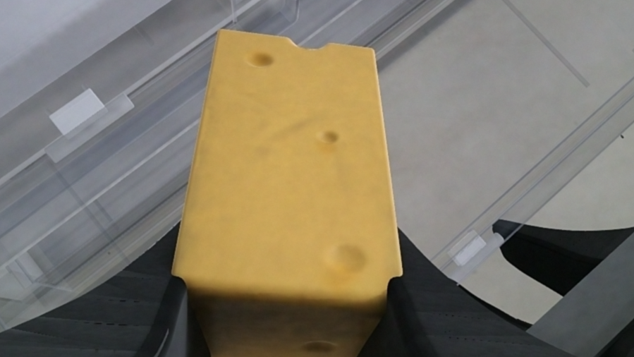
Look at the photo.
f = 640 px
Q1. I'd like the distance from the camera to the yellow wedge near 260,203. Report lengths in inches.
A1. 4 inches

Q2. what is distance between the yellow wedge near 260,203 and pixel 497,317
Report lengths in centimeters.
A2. 4 centimeters

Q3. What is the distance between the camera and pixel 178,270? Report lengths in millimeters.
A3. 90 millimeters

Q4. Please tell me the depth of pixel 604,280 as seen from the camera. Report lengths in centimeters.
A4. 14 centimeters

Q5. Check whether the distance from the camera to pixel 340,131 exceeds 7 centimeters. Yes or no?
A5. yes

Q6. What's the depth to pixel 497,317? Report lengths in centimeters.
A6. 8 centimeters

